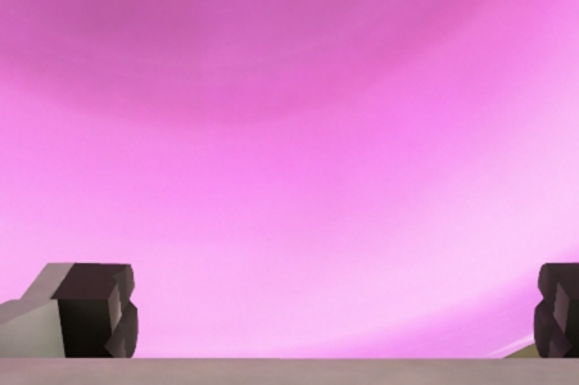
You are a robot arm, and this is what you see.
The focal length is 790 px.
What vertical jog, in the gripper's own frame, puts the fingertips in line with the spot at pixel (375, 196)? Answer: The up/down offset of the spot at pixel (375, 196) from the tool axis, in the gripper's own frame, is 1.4 centimetres down.
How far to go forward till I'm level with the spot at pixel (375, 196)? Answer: Depth-wise, along the approach, the spot at pixel (375, 196) lies in front of the fingers by 9.2 centimetres.
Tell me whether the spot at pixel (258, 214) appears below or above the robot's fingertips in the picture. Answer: The spot at pixel (258, 214) appears above the robot's fingertips in the picture.
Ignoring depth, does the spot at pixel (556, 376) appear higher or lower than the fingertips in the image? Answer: The spot at pixel (556, 376) is lower in the image.
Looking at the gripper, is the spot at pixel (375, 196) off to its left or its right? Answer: Relative to my fingers, the spot at pixel (375, 196) is on my right.
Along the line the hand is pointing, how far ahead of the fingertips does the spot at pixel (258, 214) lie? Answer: The gripper's remaining advance to be level with the spot at pixel (258, 214) is 8.7 centimetres.
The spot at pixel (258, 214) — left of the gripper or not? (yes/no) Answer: yes
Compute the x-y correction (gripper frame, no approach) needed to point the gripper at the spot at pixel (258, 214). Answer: The sideways and vertical offset from the gripper's axis to the spot at pixel (258, 214) is 2.1 centimetres left and 1.8 centimetres down.
